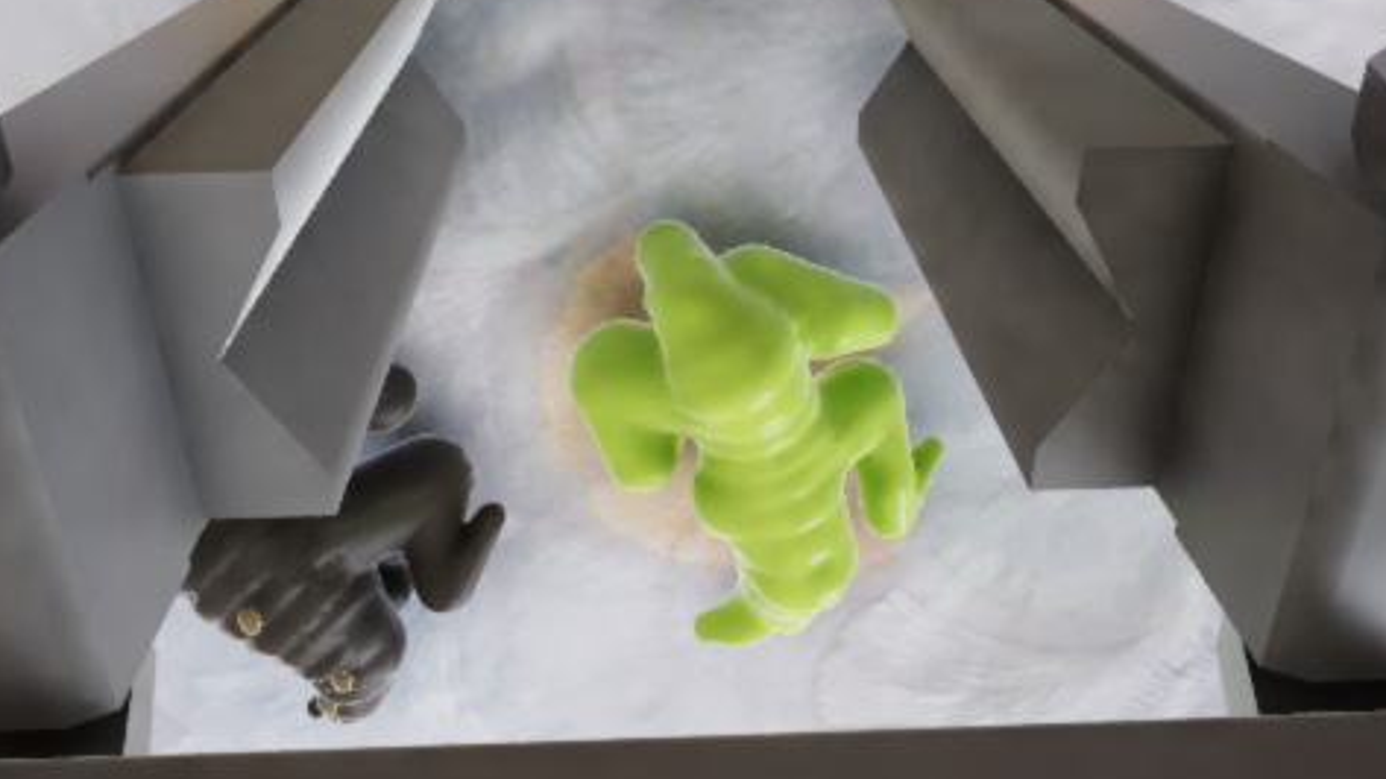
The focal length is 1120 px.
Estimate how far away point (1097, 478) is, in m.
0.063
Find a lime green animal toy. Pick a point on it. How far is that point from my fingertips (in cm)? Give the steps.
Where the fingertips would meet: at (661, 42), depth ~ 10.9 cm
Lime green animal toy: at (710, 326), depth ~ 11.2 cm
Ahead = object depth - fingertip depth = 11.2 - 10.9 = 0.3 cm
Right of the fingertips ~ 0.5 cm
Down from the fingertips ~ 2.8 cm
Total distance = sqrt(ahead**2 + right**2 + down**2) = sqrt(0.3**2 + 0.5**2 + 2.8**2) = 2.9 cm
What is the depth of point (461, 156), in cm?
10.9
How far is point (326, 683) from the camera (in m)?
0.128
